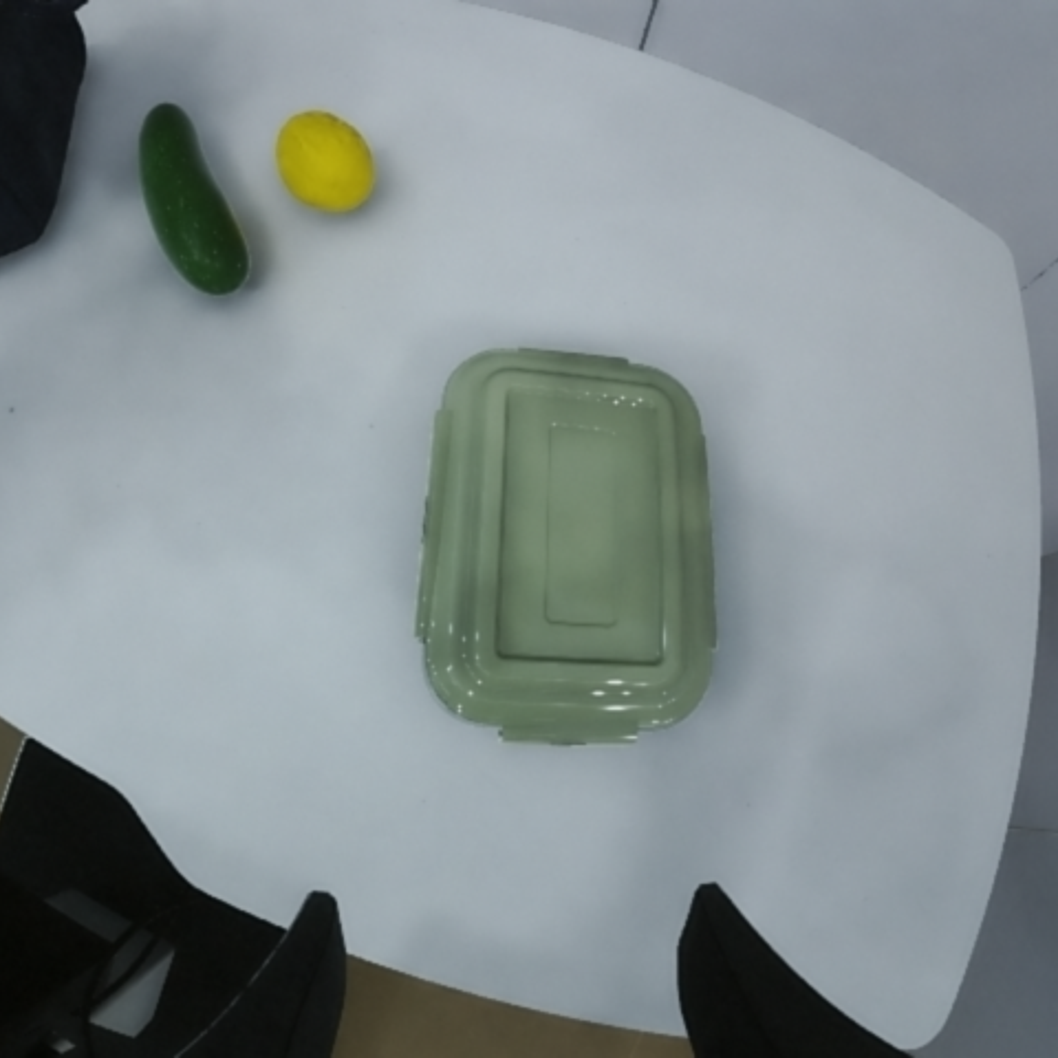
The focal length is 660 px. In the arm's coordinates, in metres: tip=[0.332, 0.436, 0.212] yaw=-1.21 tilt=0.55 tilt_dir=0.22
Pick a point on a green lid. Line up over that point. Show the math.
Green lid: at (602, 514)
Where the gripper would land: (462, 822)
Error right in the picture: about 0.046 m
Error up in the picture: about 0.112 m
Picture right, in the arm's axes = (cos(yaw), sin(yaw)) = (cos(-1.21), sin(-1.21)) = (0.353, -0.936)
Picture up, in the arm's axes = (-sin(yaw), cos(yaw)) = (0.936, 0.353)
Move = error right * picture right + error up * picture up = 0.046 * (0.353, -0.936) + 0.112 * (0.936, 0.353) = (0.121, -0.004) m
New position = tip + move = (0.332, 0.436) + (0.121, -0.004) = (0.453, 0.432) m
Length of the move = sqrt(0.121^2 + (-0.004)^2) = 0.121 m
Lined up before the move (within 0.02 m)? 0.121 >= 0.02, so no
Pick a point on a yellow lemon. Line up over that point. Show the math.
Yellow lemon: at (344, 177)
Where the gripper would land: (462, 822)
Error right in the picture: about -0.062 m
Error up in the picture: about 0.296 m
Picture right, in the arm's axes = (cos(yaw), sin(yaw)) = (cos(-1.21), sin(-1.21)) = (0.353, -0.936)
Picture up, in the arm's axes = (-sin(yaw), cos(yaw)) = (0.936, 0.353)
Move = error right * picture right + error up * picture up = -0.062 * (0.353, -0.936) + 0.296 * (0.936, 0.353) = (0.255, 0.163) m
New position = tip + move = (0.332, 0.436) + (0.255, 0.163) = (0.587, 0.599) m
Length of the move = sqrt(0.255^2 + 0.163^2) = 0.303 m
Lined up before the move (within 0.02 m)? 0.303 >= 0.02, so no
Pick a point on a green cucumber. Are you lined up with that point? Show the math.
Green cucumber: at (184, 168)
Where the gripper would land: (462, 822)
Error right in the picture: about -0.147 m
Error up in the picture: about 0.299 m
Picture right, in the arm's axes = (cos(yaw), sin(yaw)) = (cos(-1.21), sin(-1.21)) = (0.353, -0.936)
Picture up, in the arm's axes = (-sin(yaw), cos(yaw)) = (0.936, 0.353)
Move = error right * picture right + error up * picture up = -0.147 * (0.353, -0.936) + 0.299 * (0.936, 0.353) = (0.228, 0.243) m
New position = tip + move = (0.332, 0.436) + (0.228, 0.243) = (0.560, 0.679) m
Length of the move = sqrt(0.228^2 + 0.243^2) = 0.333 m
Lined up (within 0.02 m)? 0.333 >= 0.02, so no
